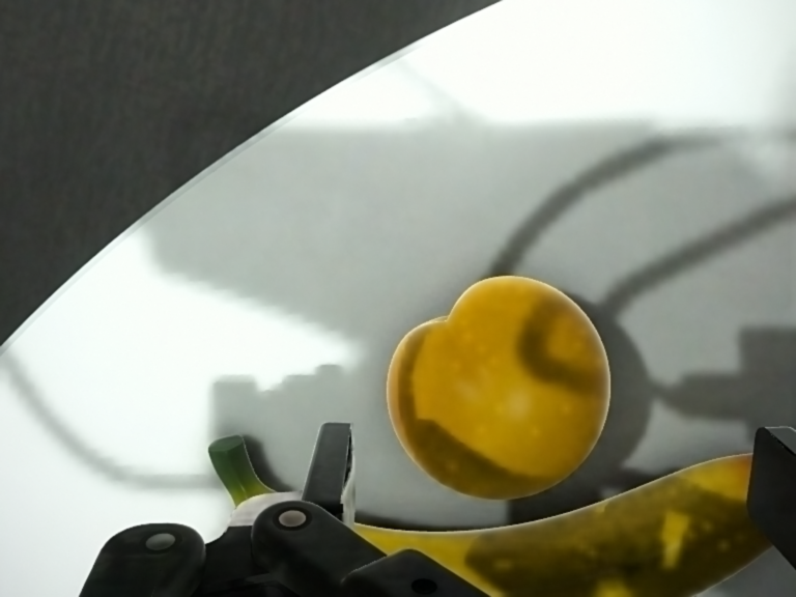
1. To line the hand up with the yellow round fruit located at (464, 401), how far left or right, and how far up or down? Answer in centimetres.
left: 1.7 and up: 0.5
2. Looking at the image, how far left or right of the fingertips is the surface at (490, 140)? Answer in centimetres.
left: 0.6
3. how far left or right do the fingers have to go to be in line with the surface at (769, 545)
Answer in centimetres.
right: 7.4
4. If I want the fingers aimed exactly at the surface at (255, 223), how do I shift them without going forward? Answer in centimetres.
left: 7.7 and up: 4.2
